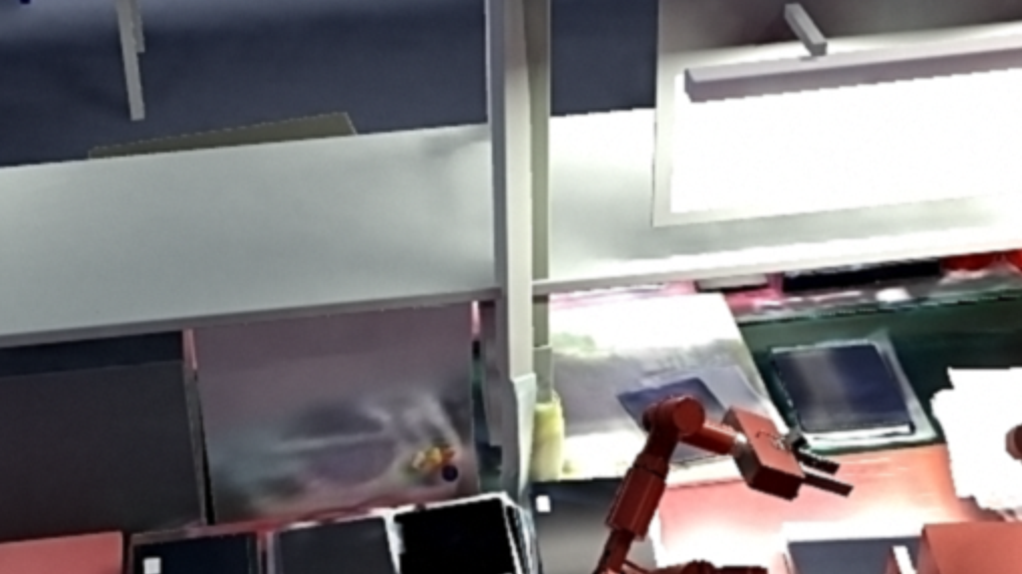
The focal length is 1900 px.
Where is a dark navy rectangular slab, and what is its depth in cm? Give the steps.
Position in the image: (824, 378)
Edges: (787, 395), (895, 384)
Size in the image = √((895 - 787)² + (395 - 384)²) = 109 px
True size ≈ 19.6 cm
Distance = focal length · true size / size in the image = 1900 · 19.6 / 109 = 341.7 cm
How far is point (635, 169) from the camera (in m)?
3.26
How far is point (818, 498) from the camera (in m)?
3.16
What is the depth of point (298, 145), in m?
3.40
